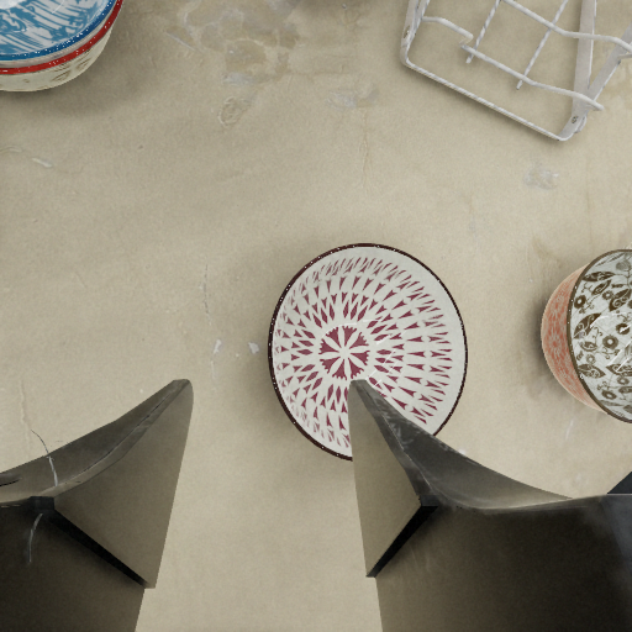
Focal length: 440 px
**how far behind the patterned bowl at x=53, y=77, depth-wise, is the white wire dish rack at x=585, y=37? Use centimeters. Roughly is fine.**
10

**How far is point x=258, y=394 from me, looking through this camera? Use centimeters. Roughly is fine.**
27

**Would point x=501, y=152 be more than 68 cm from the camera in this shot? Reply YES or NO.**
NO

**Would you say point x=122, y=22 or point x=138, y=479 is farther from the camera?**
point x=122, y=22

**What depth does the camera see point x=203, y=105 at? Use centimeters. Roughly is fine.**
28

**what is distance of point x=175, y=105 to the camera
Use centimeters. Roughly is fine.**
27

